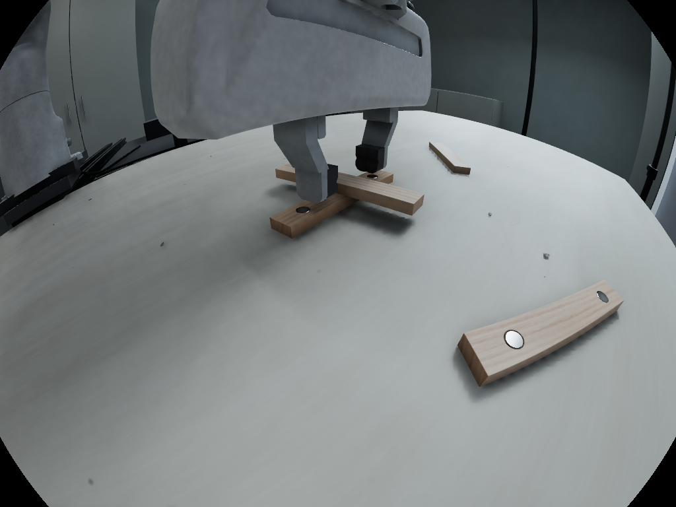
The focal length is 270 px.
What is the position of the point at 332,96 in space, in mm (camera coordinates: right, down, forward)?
(-2, -64, 96)

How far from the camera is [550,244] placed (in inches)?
5.15

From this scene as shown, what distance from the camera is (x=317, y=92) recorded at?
0.09m

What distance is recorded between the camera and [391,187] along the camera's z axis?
0.15 metres

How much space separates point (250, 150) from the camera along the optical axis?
30.1cm

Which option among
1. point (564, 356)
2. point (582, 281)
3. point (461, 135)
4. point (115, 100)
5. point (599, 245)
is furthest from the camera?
point (115, 100)

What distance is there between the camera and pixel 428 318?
0.300 ft

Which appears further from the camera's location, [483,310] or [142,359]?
[483,310]

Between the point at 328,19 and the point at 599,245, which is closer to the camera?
the point at 328,19

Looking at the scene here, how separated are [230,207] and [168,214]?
0.165 feet

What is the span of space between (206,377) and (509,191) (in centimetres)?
25.3

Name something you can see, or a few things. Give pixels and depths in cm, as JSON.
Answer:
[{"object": "plain wooden stick", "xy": [401, 203], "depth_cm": 13.8}]

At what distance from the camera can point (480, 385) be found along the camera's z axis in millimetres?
67

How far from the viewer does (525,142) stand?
1.539ft

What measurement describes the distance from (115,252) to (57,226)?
6.40 inches

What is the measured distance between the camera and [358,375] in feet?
0.24

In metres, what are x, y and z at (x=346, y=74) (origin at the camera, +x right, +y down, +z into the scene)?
(0.004, -0.077, 0.097)

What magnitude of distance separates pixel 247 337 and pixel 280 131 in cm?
8.9
